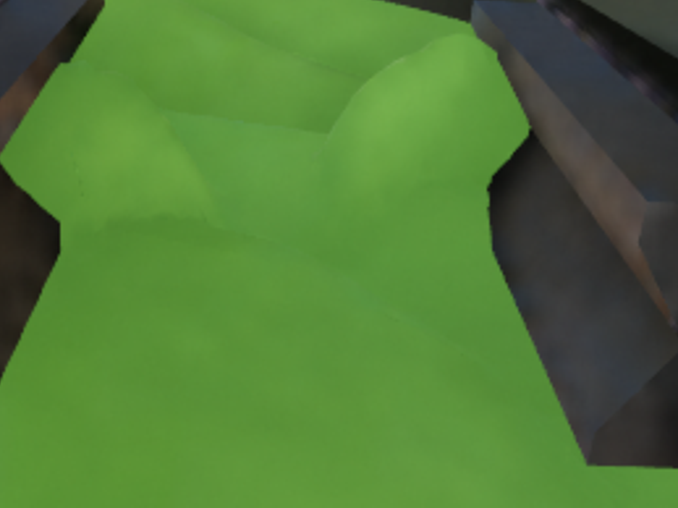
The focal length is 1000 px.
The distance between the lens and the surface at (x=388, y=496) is 84 millimetres.
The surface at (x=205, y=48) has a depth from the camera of 128 millimetres.
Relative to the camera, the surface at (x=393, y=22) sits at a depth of 141 millimetres.
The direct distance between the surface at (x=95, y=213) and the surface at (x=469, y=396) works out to 38 millimetres.
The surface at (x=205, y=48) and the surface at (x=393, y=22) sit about 28 millimetres from each other.
